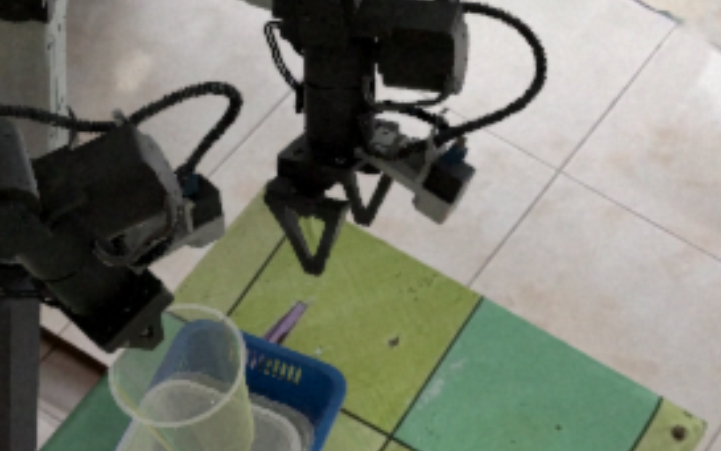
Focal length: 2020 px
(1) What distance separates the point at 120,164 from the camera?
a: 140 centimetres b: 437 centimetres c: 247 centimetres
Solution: a
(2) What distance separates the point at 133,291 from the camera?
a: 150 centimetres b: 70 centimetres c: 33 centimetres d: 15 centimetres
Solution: a
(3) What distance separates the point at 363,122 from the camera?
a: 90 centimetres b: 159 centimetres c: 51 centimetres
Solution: b
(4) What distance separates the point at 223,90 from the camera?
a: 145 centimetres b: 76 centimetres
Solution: a
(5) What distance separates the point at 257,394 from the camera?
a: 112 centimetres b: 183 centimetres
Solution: b
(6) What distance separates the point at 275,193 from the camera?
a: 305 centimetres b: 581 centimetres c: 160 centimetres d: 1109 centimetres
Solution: c
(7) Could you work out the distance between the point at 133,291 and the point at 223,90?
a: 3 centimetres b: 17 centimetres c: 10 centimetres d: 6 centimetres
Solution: b
